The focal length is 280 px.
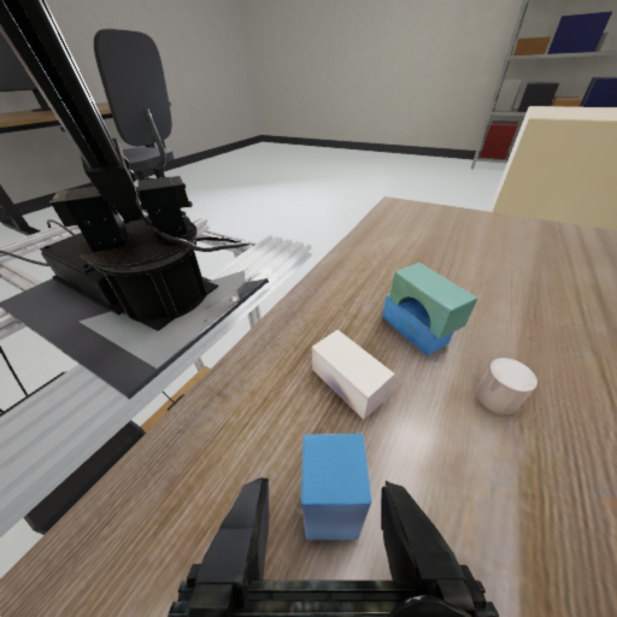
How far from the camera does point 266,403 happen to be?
222 mm

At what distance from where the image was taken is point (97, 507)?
0.171 meters

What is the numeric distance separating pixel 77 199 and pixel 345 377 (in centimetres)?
25.3

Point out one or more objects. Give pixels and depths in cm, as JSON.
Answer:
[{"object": "natural wood cylinder", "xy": [497, 397], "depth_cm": 20.1}, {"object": "green block", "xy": [444, 294], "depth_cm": 22.2}, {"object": "blue block", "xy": [346, 482], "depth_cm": 12.2}, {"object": "natural wood block", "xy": [364, 388], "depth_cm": 19.4}]

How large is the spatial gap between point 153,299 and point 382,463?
0.810 feet

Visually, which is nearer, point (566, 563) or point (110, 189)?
point (566, 563)

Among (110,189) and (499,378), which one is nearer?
(499,378)

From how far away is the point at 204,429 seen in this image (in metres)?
0.207

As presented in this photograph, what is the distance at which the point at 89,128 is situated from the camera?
174 mm

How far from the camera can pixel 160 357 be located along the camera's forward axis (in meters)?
0.258

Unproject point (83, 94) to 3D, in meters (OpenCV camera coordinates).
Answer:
(-0.123, -0.117, 0.156)

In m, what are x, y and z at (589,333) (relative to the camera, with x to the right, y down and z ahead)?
(0.265, 0.023, 0.268)

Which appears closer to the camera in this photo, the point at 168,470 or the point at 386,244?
the point at 168,470

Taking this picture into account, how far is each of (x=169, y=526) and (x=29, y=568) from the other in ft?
0.232

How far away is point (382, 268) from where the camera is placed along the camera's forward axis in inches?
14.36

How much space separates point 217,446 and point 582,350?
317 mm

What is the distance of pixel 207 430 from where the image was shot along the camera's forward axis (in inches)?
8.12

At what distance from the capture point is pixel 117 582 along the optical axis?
14.6 cm
